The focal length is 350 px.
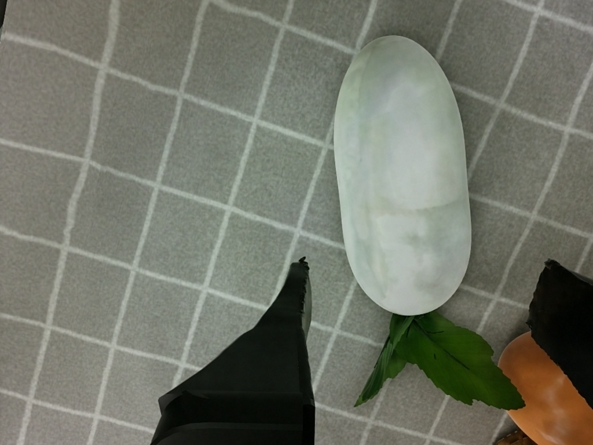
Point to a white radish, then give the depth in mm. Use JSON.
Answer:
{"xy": [409, 168], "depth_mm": 141}

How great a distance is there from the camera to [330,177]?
18.7 centimetres

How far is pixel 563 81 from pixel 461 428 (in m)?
0.204

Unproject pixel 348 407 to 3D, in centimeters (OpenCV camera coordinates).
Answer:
(3.1, 11.0, 21.1)

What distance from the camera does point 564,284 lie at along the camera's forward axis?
0.352 ft

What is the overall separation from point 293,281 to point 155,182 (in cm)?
11.8

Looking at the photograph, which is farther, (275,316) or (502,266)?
(502,266)

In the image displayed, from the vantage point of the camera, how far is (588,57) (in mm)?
181

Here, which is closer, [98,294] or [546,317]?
[546,317]

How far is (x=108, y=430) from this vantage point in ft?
0.697

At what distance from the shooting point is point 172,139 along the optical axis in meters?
0.182

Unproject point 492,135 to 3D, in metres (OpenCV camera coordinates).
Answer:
(0.103, -0.046, 0.187)

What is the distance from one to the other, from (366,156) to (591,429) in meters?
0.158

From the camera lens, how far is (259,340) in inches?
2.87

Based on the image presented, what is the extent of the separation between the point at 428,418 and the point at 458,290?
8.3 centimetres

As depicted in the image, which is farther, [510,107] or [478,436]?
[478,436]

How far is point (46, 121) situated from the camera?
18.0 cm

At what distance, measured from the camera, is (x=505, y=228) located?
0.625 ft
